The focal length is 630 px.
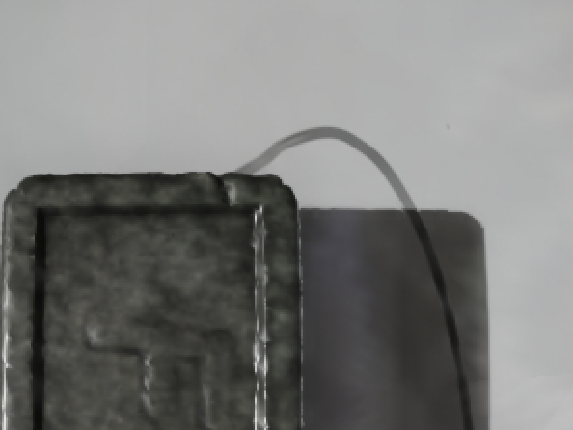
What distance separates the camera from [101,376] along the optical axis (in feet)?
0.309

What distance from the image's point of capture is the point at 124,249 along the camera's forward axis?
100 mm

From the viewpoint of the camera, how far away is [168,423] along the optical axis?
94 millimetres

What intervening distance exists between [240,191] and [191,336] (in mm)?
25

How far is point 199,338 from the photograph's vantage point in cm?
9.8

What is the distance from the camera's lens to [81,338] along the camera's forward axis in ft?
0.312

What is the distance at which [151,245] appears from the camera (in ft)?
0.332

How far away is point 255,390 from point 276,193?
3.2cm

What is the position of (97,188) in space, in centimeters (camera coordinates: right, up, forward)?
(-3.1, 0.5, 10.1)

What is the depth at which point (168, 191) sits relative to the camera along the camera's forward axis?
0.337 ft

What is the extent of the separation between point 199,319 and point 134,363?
0.013 meters

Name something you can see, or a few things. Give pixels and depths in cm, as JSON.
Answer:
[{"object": "dark grey block", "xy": [176, 367], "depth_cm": 9.7}]

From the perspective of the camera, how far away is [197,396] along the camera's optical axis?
0.316 ft

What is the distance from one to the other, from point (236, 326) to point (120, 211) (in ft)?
0.088

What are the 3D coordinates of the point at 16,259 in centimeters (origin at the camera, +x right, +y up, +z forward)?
(-4.3, -0.7, 9.5)
